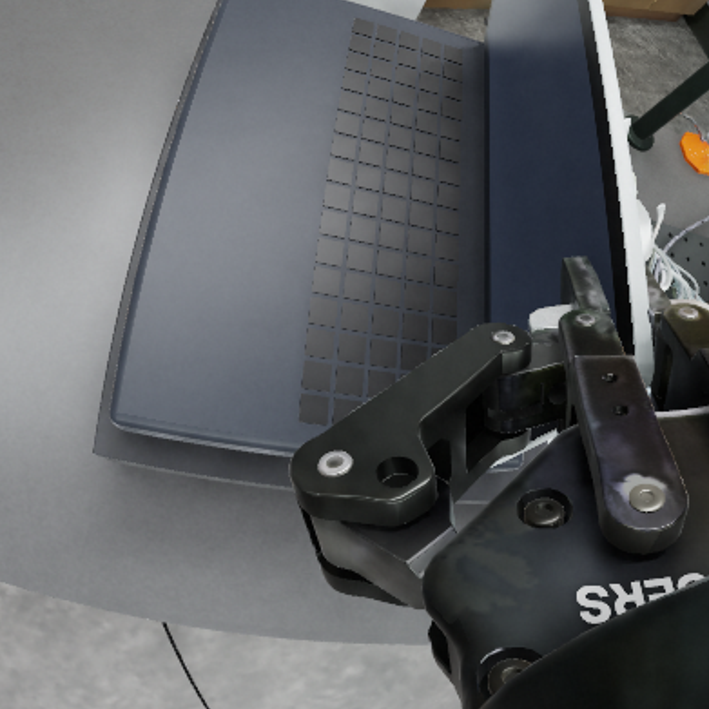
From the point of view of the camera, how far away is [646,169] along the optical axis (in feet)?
2.09

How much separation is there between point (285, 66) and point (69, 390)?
0.936 ft

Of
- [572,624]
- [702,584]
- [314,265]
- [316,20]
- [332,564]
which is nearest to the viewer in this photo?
[702,584]

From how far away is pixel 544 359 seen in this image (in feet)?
0.40

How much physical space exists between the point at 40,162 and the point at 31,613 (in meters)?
1.06

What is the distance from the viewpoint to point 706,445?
8.5 cm

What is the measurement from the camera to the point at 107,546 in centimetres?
40.7

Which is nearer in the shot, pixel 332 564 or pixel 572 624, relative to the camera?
pixel 572 624

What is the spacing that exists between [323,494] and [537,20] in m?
0.24

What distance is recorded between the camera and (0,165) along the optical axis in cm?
44.1

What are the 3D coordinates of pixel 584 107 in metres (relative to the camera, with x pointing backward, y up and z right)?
(-0.162, 0.075, 0.070)

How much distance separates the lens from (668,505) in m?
0.07

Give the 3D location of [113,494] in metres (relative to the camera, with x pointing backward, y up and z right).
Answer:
(-0.418, -0.107, -0.179)

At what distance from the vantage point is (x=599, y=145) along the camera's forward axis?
0.490 feet

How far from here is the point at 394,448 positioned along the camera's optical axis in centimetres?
9.5

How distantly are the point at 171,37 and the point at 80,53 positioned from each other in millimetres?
92

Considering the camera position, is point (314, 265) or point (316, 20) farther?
point (316, 20)

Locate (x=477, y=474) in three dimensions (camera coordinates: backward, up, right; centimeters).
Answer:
(-12.2, -2.5, 2.5)

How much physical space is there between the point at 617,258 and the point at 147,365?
254 mm

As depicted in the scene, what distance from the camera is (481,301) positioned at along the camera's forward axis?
0.38 metres

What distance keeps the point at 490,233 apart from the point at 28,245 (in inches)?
14.19

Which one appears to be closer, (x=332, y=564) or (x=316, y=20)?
(x=332, y=564)

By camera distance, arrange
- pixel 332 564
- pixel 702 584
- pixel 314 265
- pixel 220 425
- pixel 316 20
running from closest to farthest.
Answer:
1. pixel 702 584
2. pixel 332 564
3. pixel 220 425
4. pixel 314 265
5. pixel 316 20
